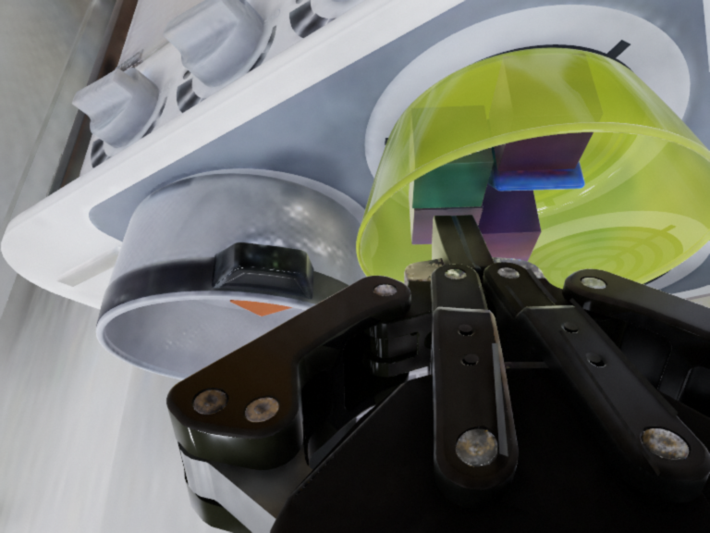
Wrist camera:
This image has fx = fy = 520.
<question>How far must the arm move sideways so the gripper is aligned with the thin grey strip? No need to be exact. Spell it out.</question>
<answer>Left by eighteen centimetres</answer>
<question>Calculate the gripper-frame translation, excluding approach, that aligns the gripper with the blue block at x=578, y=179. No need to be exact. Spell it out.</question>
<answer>Right by four centimetres, up by two centimetres</answer>
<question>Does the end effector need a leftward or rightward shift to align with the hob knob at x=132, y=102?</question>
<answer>Left</answer>
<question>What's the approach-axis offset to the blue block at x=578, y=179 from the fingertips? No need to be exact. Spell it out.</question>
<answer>One centimetre</answer>
